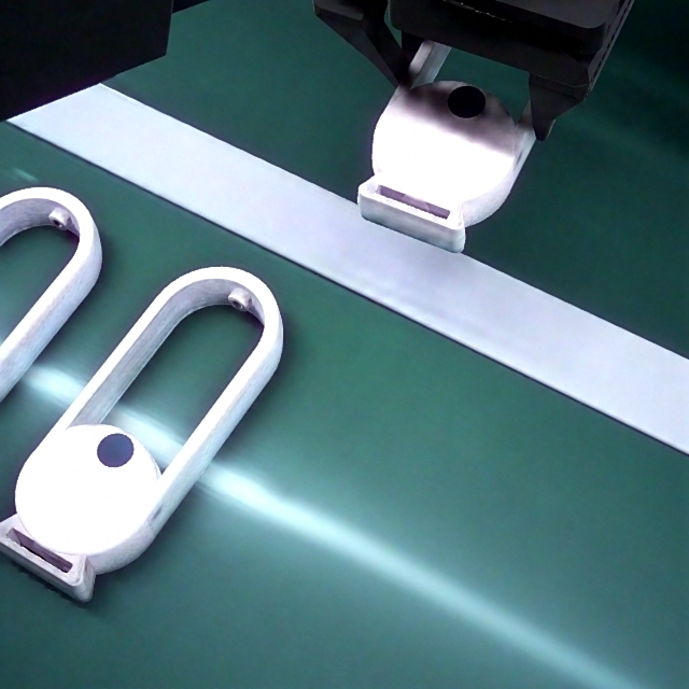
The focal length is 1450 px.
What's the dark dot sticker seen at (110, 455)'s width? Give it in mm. About 14 mm
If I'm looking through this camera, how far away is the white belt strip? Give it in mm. About 582 mm
